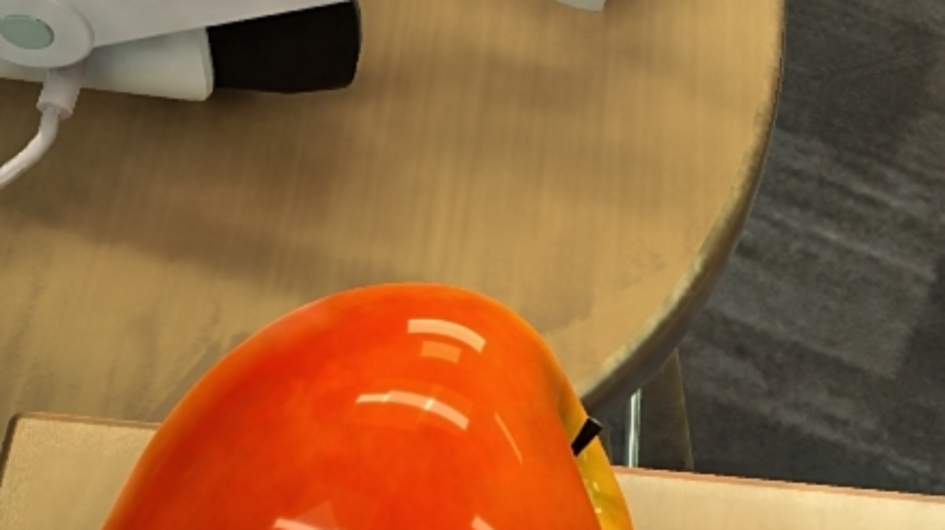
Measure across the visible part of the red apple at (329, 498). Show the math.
Actual size ≈ 8.0 cm
Opposite edges: (115, 498), (624, 498)
Size in the image = 624 - 115 = 509 px
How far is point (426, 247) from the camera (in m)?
0.495
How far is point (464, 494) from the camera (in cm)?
26.4
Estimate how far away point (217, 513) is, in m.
0.269
